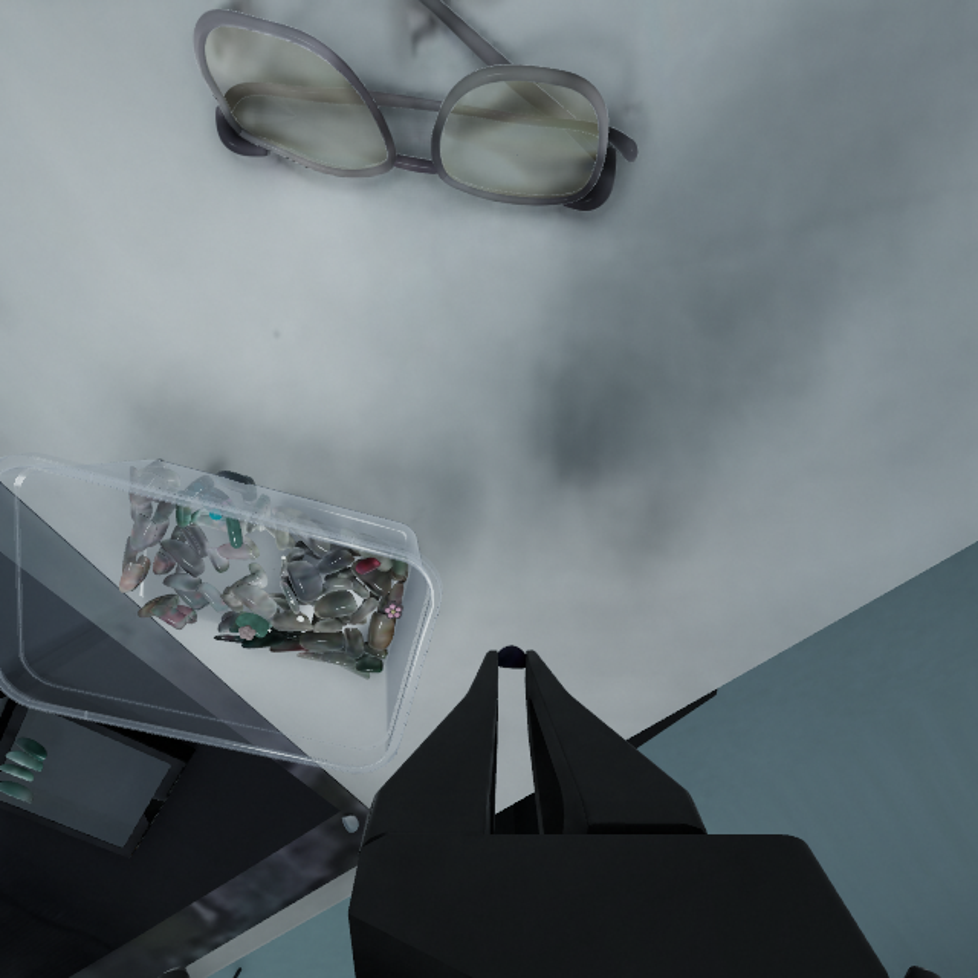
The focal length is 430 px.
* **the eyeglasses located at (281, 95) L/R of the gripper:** left
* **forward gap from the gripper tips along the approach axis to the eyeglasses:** 5.2 cm
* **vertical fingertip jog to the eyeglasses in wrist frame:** up: 17.8 cm
